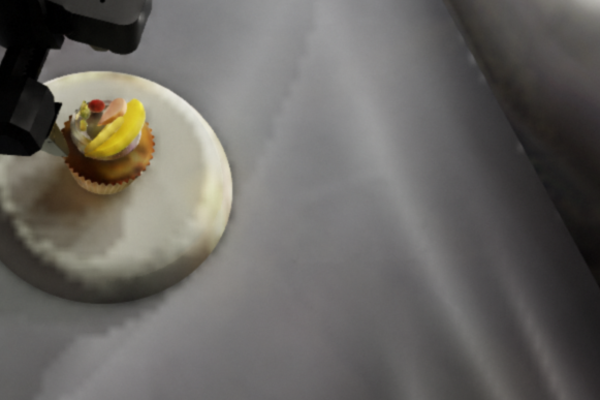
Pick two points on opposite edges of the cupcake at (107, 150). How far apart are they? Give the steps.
Actual size ≈ 6.9 cm
Edges: (107, 100), (107, 194)
Size in the image = 194 - 100 = 94 px
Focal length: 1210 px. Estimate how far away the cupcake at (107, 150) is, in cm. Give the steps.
Depth = focal length × actual size / size in the image = 1210 × 6.9 / 94 = 88.8 cm
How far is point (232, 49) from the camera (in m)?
1.013
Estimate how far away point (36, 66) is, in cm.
74.2
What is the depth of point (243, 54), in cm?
101.2
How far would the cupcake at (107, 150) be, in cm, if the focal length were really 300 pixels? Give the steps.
Depth = focal length × actual size / size in the image = 300 × 6.9 / 94 = 22.0 cm
